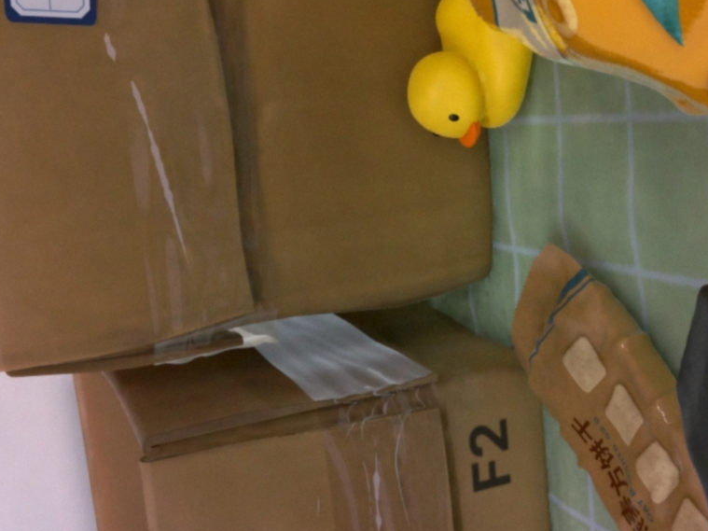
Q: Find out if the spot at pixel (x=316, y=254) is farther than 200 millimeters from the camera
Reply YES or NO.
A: YES
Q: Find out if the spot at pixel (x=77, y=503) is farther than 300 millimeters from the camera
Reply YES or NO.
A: YES
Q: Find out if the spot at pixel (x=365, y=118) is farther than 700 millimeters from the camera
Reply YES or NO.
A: NO
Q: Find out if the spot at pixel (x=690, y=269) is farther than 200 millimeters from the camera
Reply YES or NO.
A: YES
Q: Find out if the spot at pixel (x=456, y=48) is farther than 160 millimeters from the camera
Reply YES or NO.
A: YES
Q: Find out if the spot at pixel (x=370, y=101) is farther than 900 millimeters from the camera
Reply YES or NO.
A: NO
